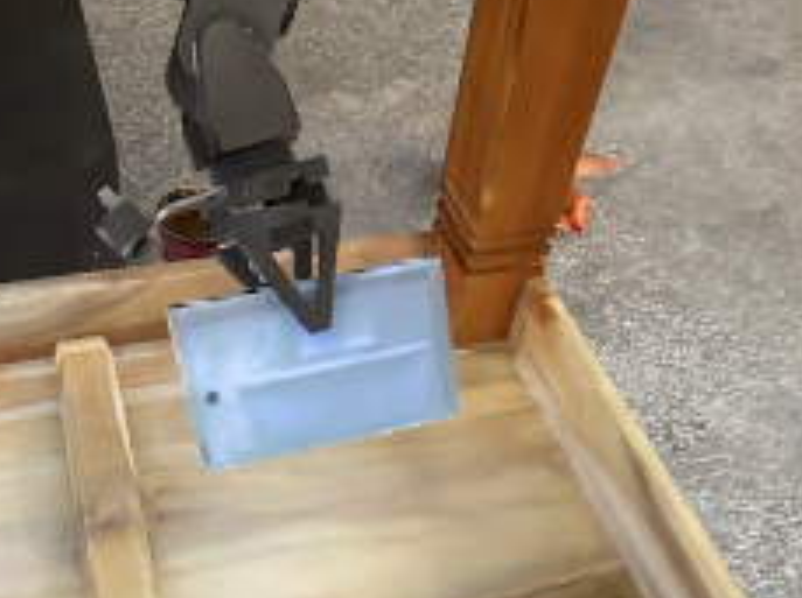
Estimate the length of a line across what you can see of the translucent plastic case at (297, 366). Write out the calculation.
Physical span ≈ 18.0 cm
Endpoints: (182, 390), (451, 336)
Span in the image = sqrt((451 - 182)^2 + (390 - 336)^2) = 274 px
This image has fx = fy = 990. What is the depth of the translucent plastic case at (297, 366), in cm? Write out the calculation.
Depth = focal length * physical span / span in the image = 990 * 18.0 / 274 = 65.0 cm
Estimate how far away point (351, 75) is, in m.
1.767
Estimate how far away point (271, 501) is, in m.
0.711
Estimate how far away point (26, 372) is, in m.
0.774
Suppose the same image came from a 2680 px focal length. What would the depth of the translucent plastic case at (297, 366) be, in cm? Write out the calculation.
Depth = focal length * physical span / span in the image = 2680 * 18.0 / 274 = 176.1 cm
